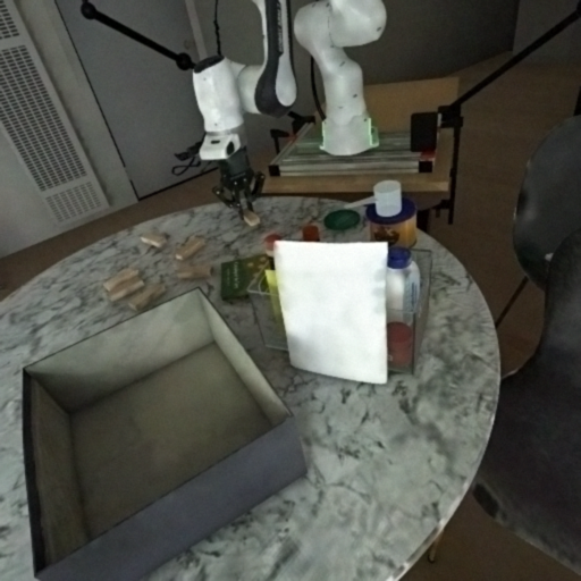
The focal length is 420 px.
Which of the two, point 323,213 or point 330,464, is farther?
point 323,213

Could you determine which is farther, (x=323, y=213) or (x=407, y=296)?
(x=323, y=213)

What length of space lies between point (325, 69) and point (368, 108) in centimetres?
70.8

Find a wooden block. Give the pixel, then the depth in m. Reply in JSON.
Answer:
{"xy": [190, 274], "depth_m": 0.900}

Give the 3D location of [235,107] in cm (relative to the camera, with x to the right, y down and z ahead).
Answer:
(-11.6, -38.8, 88.0)

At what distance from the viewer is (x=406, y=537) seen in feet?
1.450

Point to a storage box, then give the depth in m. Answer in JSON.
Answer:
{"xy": [169, 398], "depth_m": 0.642}

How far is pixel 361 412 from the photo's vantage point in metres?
0.572

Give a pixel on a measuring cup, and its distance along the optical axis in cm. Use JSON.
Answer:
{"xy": [392, 198], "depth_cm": 70.2}

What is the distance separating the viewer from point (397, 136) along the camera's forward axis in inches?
53.55

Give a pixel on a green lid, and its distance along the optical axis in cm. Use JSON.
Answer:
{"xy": [336, 221], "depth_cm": 98.9}

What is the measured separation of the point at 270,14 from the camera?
0.800 m

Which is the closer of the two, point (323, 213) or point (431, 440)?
point (431, 440)

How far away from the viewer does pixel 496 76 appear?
130.6cm

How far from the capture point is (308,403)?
598 mm

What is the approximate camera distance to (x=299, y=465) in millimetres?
496

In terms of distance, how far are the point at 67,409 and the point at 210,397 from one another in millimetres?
226

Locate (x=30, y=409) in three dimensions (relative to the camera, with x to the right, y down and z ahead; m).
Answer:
(-0.337, 0.153, 0.537)

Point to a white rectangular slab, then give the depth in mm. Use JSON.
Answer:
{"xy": [340, 276], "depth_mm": 508}

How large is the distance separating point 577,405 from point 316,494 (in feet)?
2.182

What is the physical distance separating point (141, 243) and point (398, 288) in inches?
28.70

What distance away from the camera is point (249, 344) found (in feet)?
2.344
